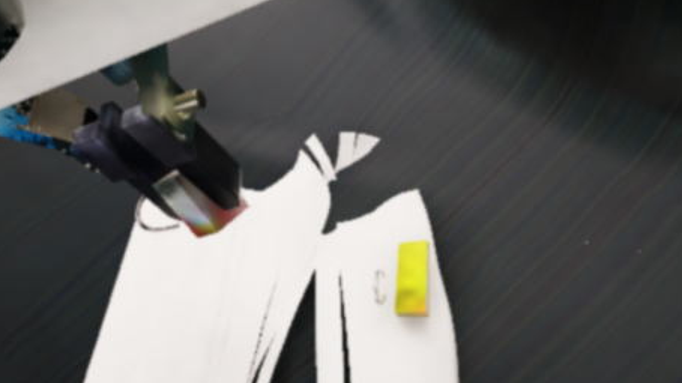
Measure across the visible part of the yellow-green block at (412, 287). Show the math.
Physical size: about 3.1 cm
Endpoints: (412, 241), (412, 316)
Size in pixels = 316 - 241 = 75 px
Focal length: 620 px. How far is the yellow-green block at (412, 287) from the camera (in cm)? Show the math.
Distance = focal length * physical size / size in pixels = 620 * 3.1 / 75 = 25.6 cm
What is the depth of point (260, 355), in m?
0.254
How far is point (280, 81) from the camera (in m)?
0.361
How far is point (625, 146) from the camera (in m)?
0.254
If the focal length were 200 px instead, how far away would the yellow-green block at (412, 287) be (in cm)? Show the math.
Distance = focal length * physical size / size in pixels = 200 * 3.1 / 75 = 8.3 cm
